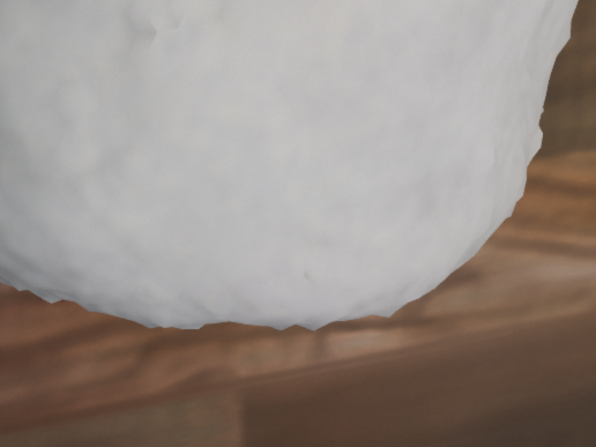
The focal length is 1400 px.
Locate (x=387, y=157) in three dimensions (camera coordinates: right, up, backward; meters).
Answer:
(0.011, 0.008, -0.170)

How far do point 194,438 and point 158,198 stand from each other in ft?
0.45

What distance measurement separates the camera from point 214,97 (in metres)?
0.16

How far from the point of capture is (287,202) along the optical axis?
168mm

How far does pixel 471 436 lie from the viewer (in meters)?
0.31

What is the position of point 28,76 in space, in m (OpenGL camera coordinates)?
(-0.030, 0.016, -0.158)

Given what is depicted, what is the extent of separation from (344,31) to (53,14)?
3.2 cm

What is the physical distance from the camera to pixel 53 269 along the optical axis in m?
0.17

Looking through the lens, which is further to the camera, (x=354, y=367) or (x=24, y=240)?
(x=354, y=367)

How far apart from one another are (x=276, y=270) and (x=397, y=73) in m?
0.03

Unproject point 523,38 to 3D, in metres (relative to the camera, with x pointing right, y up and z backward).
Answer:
(0.029, 0.024, -0.181)

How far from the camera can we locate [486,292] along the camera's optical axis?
0.980 ft

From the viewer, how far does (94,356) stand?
0.911 feet

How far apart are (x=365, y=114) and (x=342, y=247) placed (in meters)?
0.02

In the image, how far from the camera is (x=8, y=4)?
155mm

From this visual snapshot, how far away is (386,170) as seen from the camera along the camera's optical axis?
0.561 ft

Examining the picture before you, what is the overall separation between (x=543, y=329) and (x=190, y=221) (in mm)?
157

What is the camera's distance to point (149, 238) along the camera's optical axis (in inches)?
6.61

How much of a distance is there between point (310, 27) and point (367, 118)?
1.5 cm
